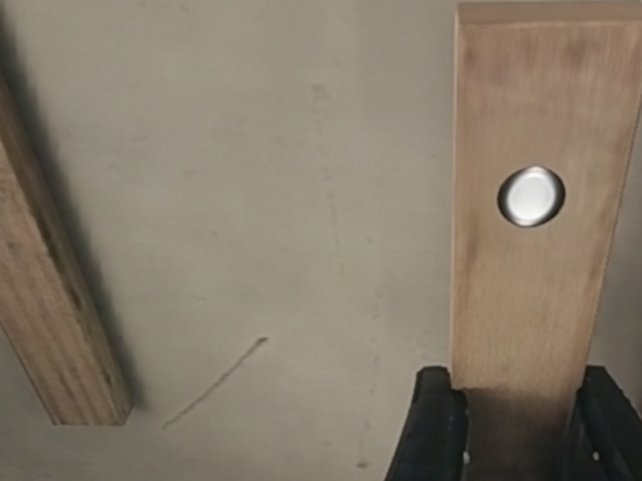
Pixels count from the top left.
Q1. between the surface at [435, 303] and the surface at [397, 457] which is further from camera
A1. The surface at [435, 303].

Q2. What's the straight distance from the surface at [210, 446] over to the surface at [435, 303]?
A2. 8.1 cm.

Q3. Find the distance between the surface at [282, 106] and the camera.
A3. 11.9 cm.

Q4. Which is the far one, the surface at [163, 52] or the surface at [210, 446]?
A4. The surface at [210, 446].

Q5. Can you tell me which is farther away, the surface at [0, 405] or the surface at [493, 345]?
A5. The surface at [0, 405].

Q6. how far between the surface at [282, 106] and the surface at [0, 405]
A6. 11.7 cm.

